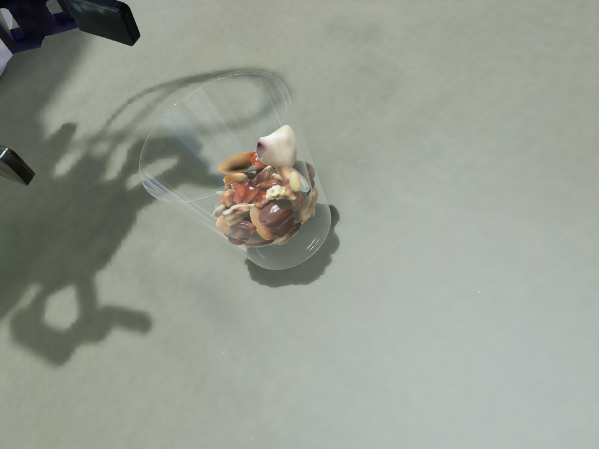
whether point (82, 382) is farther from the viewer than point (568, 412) Yep.
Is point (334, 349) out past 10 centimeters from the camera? Yep.
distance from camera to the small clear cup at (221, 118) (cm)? Around 29.3 centimeters.
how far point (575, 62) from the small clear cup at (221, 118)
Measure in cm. Around 18.4 centimeters.
